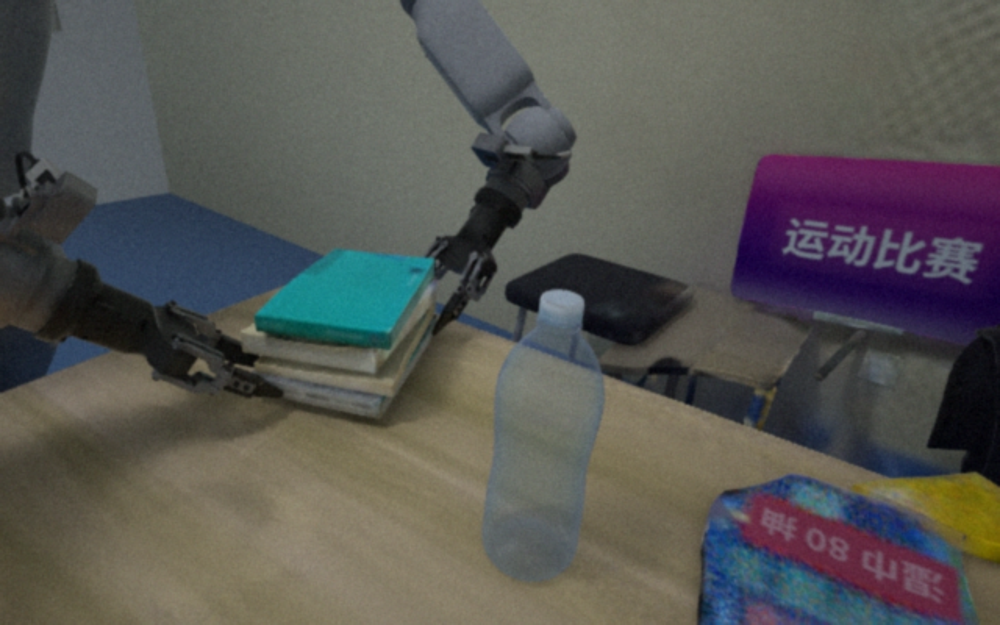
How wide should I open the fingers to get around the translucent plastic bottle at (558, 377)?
6.5 centimetres

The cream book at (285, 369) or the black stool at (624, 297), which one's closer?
the cream book

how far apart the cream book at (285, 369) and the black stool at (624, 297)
105.9 centimetres

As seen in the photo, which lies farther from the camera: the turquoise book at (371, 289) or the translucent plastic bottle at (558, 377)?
the turquoise book

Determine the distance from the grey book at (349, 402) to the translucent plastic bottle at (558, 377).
27.9 centimetres

